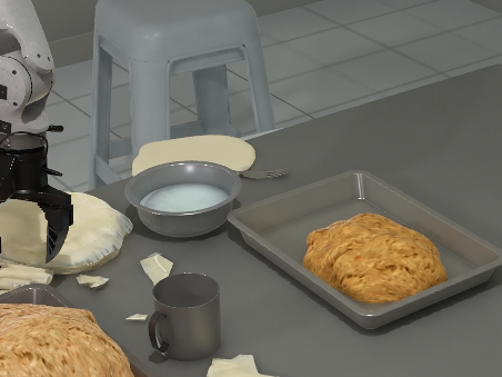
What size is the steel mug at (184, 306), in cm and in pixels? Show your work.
True span ≈ 12.7 cm
Edge pixels: (184, 272), (184, 361)
Span in the image = 361 - 272 = 89 px
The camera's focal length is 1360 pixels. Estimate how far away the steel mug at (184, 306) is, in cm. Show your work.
Depth = focal length · true span / span in the image = 1360 · 12.7 / 89 = 194.1 cm
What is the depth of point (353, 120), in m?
2.571
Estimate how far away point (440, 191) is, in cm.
231.9
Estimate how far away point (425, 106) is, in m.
2.630
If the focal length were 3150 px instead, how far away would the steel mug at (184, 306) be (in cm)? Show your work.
Depth = focal length · true span / span in the image = 3150 · 12.7 / 89 = 449.5 cm
